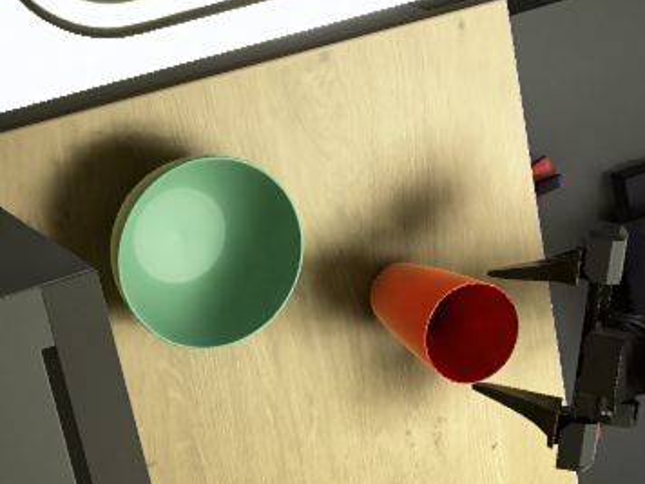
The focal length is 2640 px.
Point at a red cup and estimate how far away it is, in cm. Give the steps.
Position in the image: (471, 305)
Edge pixels: (427, 364), (457, 274)
Apparent span = √((457 - 427)² + (364 - 274)²) = 95 px
True span ≈ 7.4 cm
Depth = focal length × true span / apparent span = 2640 × 7.4 / 95 = 205.6 cm
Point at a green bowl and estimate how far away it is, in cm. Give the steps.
Position in the image: (178, 260)
Edge pixels: (206, 154), (206, 349)
Apparent span = 349 - 154 = 195 px
True span ≈ 14.5 cm
Depth = focal length × true span / apparent span = 2640 × 14.5 / 195 = 196.3 cm
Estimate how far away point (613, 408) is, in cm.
194.7
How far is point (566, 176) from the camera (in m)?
2.342
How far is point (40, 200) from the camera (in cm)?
194.5
